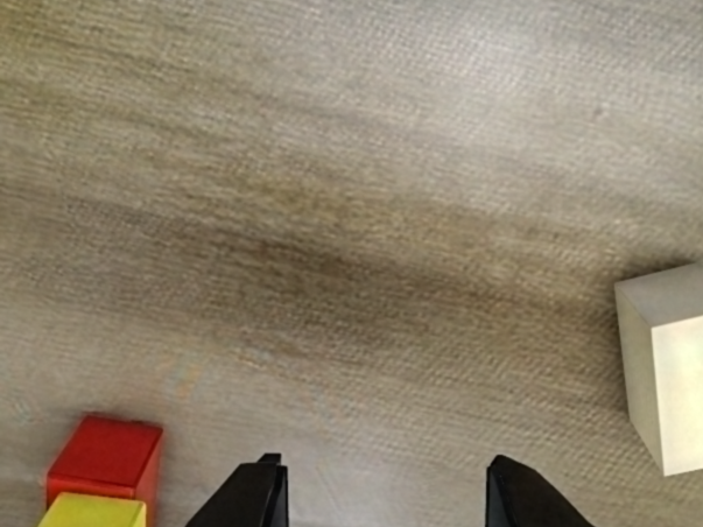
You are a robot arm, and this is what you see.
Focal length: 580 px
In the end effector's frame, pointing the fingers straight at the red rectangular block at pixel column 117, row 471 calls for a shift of 3.6 inches to the left and 0.7 inches down.
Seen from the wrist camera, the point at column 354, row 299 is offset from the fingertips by 0.4 inches to the left.
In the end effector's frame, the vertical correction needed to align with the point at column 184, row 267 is 2.0 inches up.
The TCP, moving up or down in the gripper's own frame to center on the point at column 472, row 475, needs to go 1.5 inches down.
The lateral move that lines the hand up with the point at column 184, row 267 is 2.6 inches to the left.
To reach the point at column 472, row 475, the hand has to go right.
